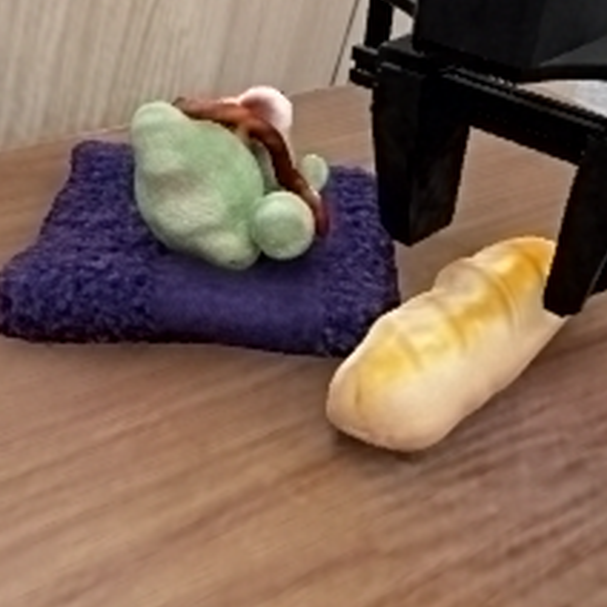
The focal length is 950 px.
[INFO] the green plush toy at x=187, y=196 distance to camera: 253mm.
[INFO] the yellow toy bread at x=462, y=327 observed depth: 228mm.
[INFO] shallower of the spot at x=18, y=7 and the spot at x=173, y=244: The spot at x=173, y=244.
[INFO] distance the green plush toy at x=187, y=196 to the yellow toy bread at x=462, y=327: 80mm.
